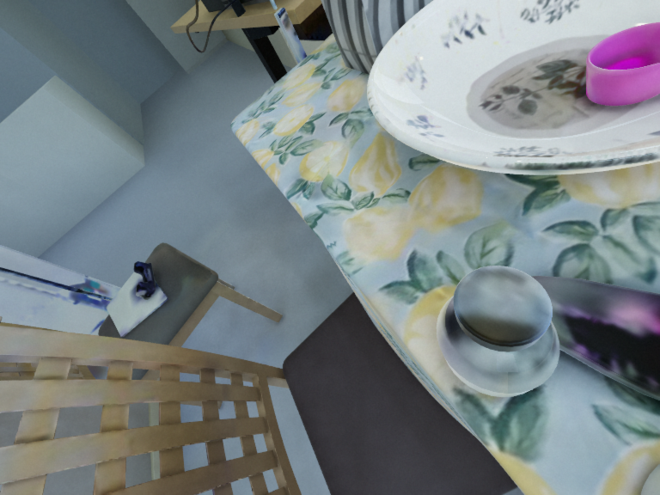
Depth to pixel <556, 339>, please.
A. 0.037 m B. 0.019 m C. 0.071 m D. 0.136 m
=> D. 0.136 m
Please compare the papers located at <124, 312> and pixel <570, 448> and say which is nearer to the camera.
A. the papers located at <124, 312> B. pixel <570, 448>
=> B. pixel <570, 448>
What is the distance between the camera and the chair located at <186, 300>?
A. 0.385 m B. 0.838 m
=> B. 0.838 m
how far behind pixel <540, 278>, depth-wise, is pixel <298, 56>?
A. 0.820 m B. 0.495 m
=> B. 0.495 m
please estimate depth for pixel <259, 413>
A. 0.492 m B. 0.235 m
=> A. 0.492 m
From the chair located at <186, 300>, how far is the papers located at <124, 312>?
A. 0.278 m B. 0.519 m C. 0.149 m D. 0.967 m
=> A. 0.278 m
0.08 m: is pixel <516, 308> farther than that from the camera?
A. Yes B. No
=> A. Yes
what is distance of pixel <436, 275> to the camera
A. 0.230 m B. 0.357 m
=> A. 0.230 m
